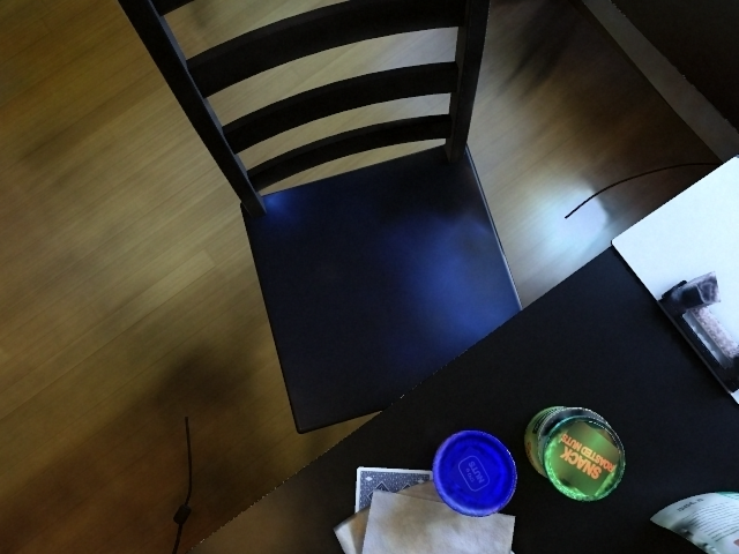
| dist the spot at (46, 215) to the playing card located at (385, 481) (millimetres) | 1299 |
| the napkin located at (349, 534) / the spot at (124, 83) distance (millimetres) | 1427 |
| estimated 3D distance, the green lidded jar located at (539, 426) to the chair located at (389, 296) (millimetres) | 413 |
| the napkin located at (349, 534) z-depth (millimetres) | 657 |
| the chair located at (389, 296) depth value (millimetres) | 991 |
